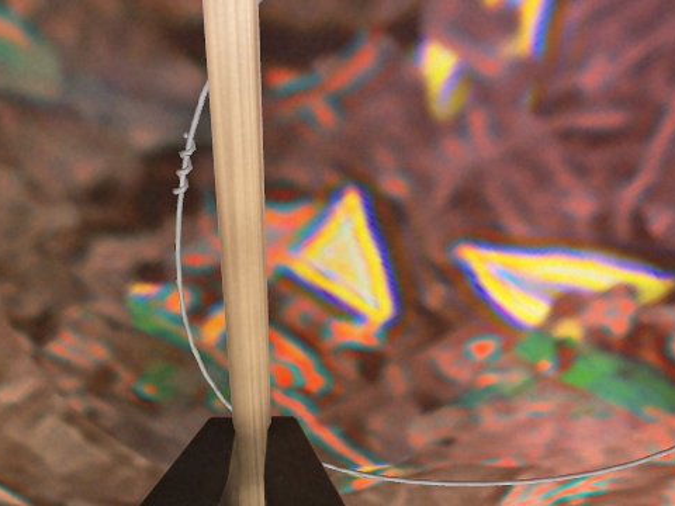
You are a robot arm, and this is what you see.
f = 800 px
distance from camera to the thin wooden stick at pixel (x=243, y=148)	82 millimetres
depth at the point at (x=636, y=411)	176 millimetres
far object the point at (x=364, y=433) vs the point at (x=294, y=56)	The point at (x=364, y=433)
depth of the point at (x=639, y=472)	188 millimetres
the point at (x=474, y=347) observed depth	167 millimetres
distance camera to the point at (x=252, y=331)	97 millimetres
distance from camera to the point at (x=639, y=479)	190 millimetres
